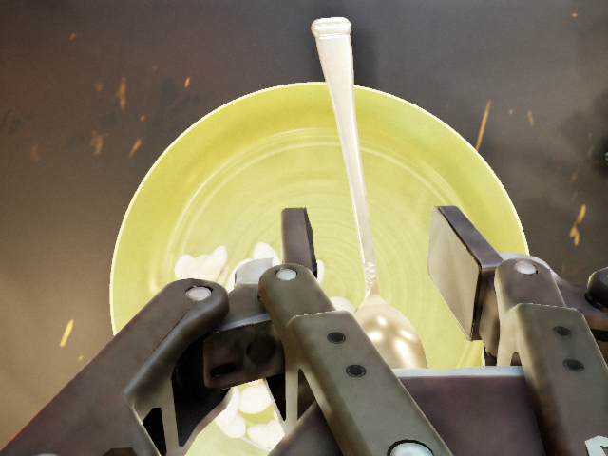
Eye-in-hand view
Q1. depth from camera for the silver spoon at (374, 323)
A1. 0.272m

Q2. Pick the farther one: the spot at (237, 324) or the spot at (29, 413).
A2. the spot at (29, 413)

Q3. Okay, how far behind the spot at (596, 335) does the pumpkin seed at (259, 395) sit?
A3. 0.148m

